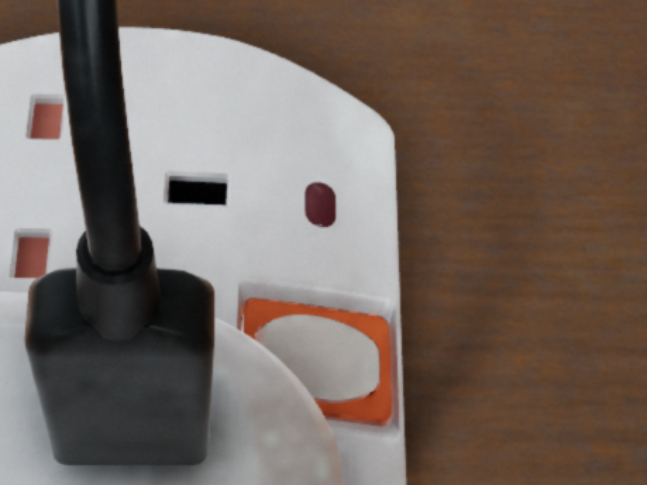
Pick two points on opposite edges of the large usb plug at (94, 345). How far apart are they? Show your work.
Actual span ≈ 1.5 cm
Edges: (25, 345), (214, 345)
Span in pixels = 214 − 25 = 189 px
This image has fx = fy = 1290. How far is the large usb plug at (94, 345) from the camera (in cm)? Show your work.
Depth = focal length × actual span / span in pixels = 1290 × 1.5 / 189 = 10.2 cm
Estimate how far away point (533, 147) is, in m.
0.22
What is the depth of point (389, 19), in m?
0.23
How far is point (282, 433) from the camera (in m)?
0.14
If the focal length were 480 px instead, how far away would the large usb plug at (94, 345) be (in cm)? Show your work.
Depth = focal length × actual span / span in pixels = 480 × 1.5 / 189 = 3.8 cm
